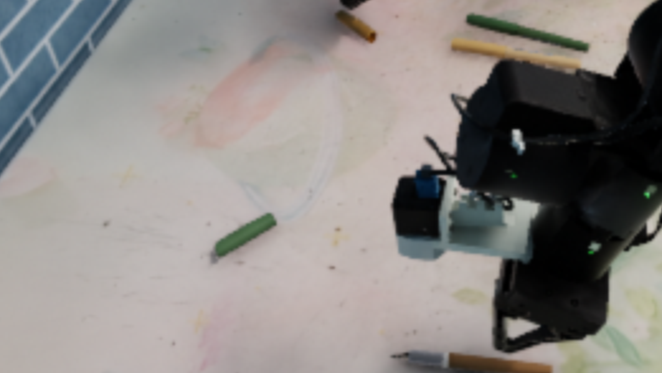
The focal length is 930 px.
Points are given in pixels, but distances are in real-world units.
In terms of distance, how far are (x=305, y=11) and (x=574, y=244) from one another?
1.955 feet

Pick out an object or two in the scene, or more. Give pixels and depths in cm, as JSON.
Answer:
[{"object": "dark orange pen", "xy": [478, 361], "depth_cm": 69.3}]

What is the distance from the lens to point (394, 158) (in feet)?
2.888

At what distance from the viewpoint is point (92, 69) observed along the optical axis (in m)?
1.036

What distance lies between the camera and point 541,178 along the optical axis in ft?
1.609

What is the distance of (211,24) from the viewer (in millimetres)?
1070

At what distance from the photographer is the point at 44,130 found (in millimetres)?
973

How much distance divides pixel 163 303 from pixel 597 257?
15.29 inches

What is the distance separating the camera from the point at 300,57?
3.311 feet

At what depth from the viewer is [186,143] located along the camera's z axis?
0.932m

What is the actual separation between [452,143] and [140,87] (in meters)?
0.333

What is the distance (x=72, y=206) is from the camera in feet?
2.918

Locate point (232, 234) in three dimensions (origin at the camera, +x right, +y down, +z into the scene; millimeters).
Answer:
(-82, 42, 820)

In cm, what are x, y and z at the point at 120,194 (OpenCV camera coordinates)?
(-18.7, 0.8, 89.3)
